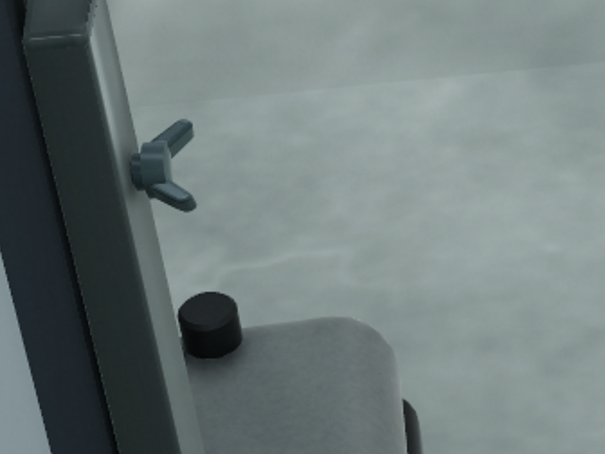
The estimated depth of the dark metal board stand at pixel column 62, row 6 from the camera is 944 millimeters.
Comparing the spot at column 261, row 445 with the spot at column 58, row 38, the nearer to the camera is the spot at column 58, row 38.
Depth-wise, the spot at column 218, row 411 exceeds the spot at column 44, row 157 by 1333 millimeters.
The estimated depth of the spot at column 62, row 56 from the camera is 936 millimeters.
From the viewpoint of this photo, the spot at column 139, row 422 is 1014 millimeters away.
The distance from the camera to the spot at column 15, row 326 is 1010 millimeters.
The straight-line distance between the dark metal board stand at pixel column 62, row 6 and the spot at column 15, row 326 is 111 millimeters.
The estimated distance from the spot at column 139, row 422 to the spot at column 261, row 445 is 1260 millimeters.
